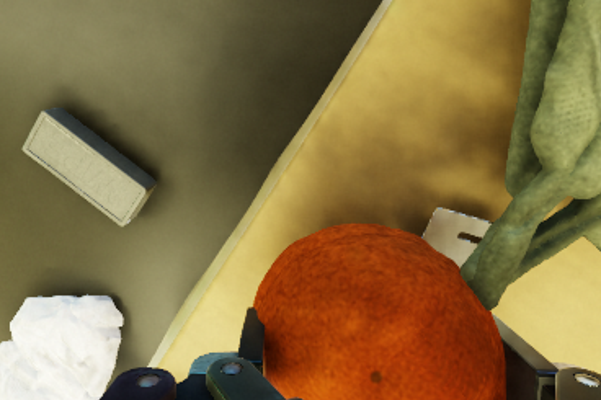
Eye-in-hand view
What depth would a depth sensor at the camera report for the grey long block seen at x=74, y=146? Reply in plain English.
17.6 inches, roughly.

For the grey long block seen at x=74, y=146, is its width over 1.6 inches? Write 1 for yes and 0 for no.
1

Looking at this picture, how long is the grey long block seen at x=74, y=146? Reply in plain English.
Somewhere around 5.1 inches.

